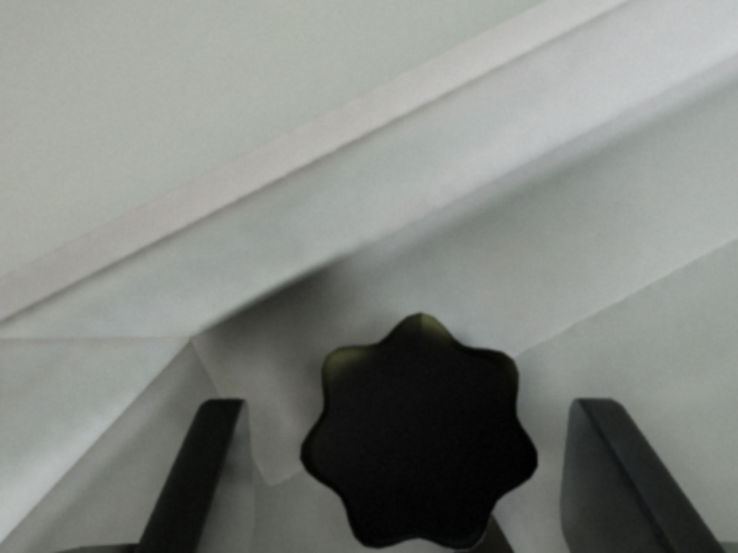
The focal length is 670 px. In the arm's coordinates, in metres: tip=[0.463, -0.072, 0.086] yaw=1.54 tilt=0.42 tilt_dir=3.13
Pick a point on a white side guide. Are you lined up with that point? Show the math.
White side guide: at (676, 138)
Spot straight below the gripper: (404, 440)
Offset right in the picture ≈ 0.045 m
Offset up in the picture ≈ 0.048 m
Picture right, in the arm's axes = (cos(yaw), sin(yaw)) = (cos(1.54), sin(1.54)) = (0.031, 1.000)
Picture up, in the arm's axes = (-sin(yaw), cos(yaw)) = (-1.000, 0.031)
Move = offset right × picture right + offset up × picture up = 0.045 × (0.031, 1.000) + 0.048 × (-1.000, 0.031) = (-0.047, 0.046) m
Goal = tip + move = (0.463, -0.072) + (-0.047, 0.046) = (0.416, -0.026) m
Length of the move = √((-0.047)² + 0.046²) = 0.066 m
Lined up (within 0.02 m)? 0.066 ≥ 0.02, so no
